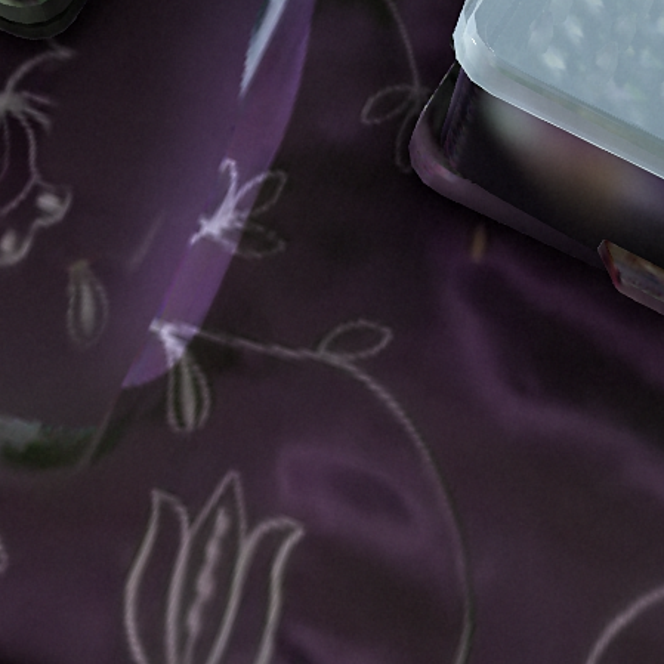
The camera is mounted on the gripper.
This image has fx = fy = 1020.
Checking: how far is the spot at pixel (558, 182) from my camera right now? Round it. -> Roughly 18cm.
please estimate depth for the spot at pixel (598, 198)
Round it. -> Roughly 18cm.
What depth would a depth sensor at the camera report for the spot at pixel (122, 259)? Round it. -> Roughly 19cm.
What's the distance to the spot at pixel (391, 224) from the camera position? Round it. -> Roughly 20cm.
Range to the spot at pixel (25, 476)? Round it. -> Roughly 18cm.
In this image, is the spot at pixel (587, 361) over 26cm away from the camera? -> No.
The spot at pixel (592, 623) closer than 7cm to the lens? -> No.
